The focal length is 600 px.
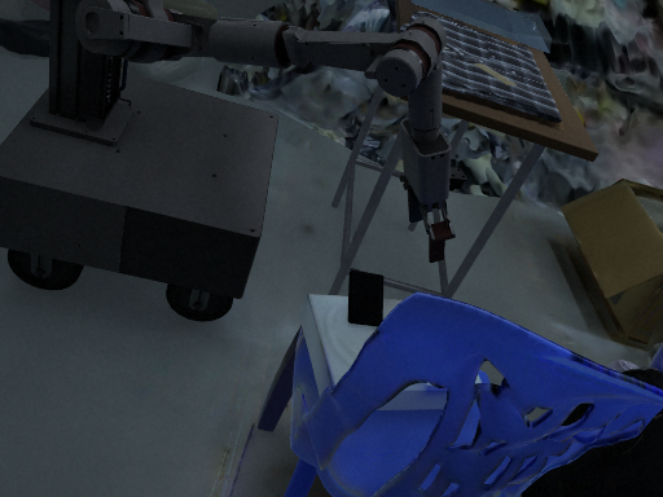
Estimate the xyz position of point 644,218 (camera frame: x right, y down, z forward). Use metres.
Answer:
(1.071, -0.104, 2.054)

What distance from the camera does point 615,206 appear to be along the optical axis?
216.6 centimetres

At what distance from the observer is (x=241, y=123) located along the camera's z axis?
1.605 metres

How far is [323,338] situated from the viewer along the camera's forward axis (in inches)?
39.43

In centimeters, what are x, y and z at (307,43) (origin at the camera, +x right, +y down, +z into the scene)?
(-2.7, -23.3, 68.0)

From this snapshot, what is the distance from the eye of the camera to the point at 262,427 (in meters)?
1.362

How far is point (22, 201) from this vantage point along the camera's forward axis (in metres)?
1.214

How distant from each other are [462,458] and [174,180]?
0.881 metres

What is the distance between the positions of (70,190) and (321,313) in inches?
22.84

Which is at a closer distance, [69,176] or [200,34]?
[200,34]

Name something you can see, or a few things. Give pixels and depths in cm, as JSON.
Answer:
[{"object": "blue plastic chair", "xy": [443, 441], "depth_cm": 72.5}, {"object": "black phone", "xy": [369, 311], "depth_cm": 107.1}]

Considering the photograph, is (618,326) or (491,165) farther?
(491,165)

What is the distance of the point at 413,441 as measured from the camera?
990mm

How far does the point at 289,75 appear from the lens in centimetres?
270.3

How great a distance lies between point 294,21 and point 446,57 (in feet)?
4.697

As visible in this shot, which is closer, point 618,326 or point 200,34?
point 200,34

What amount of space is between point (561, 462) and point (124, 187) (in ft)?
3.182

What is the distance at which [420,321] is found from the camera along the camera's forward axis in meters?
0.604
